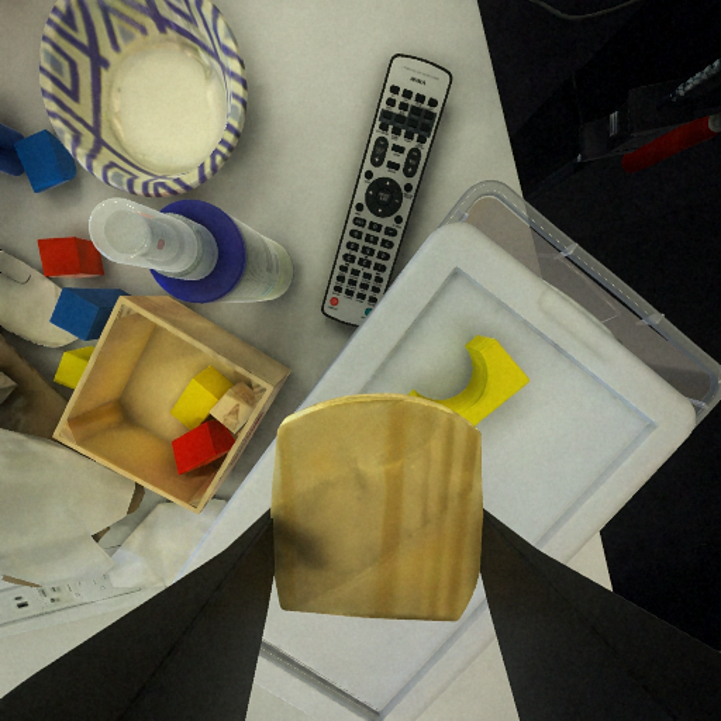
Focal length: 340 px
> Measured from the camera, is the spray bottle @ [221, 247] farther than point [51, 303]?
no
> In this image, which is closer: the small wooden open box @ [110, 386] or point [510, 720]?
Pretty sure it's the small wooden open box @ [110, 386].
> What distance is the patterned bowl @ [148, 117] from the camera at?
The patterned bowl @ [148, 117] sits about 28.2 centimeters away.
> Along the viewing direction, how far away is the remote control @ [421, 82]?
Looks like 25.6 centimeters.
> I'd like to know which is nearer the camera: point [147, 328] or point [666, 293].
Point [147, 328] is the nearer one.
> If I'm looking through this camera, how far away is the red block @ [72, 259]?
Somewhere near 27.6 centimeters.
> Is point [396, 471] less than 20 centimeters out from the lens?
yes
